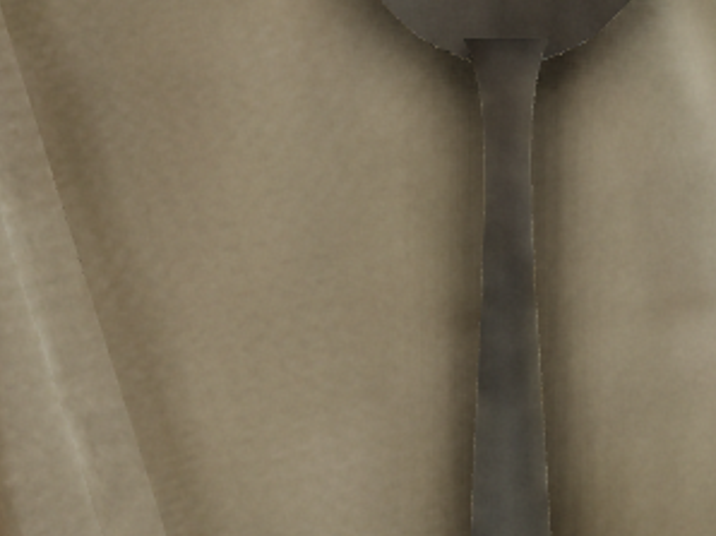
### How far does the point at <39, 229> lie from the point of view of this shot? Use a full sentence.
The point at <39, 229> has a depth from the camera of 20.9 cm.

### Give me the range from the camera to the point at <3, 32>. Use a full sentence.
The point at <3, 32> has a depth from the camera of 21.1 cm.

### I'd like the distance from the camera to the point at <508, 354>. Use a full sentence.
Seen from the camera, the point at <508, 354> lies at a depth of 18.7 cm.

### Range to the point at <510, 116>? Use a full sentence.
From where the picture was taken, the point at <510, 116> is about 19.3 cm away.

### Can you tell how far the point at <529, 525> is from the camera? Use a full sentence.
In camera coordinates, the point at <529, 525> has a depth of 18.8 cm.

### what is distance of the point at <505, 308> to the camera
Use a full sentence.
Measured from the camera, the point at <505, 308> is 18.7 cm away.

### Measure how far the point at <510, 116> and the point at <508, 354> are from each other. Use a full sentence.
The vector from the point at <510, 116> to the point at <508, 354> has a length of 2.7 cm.

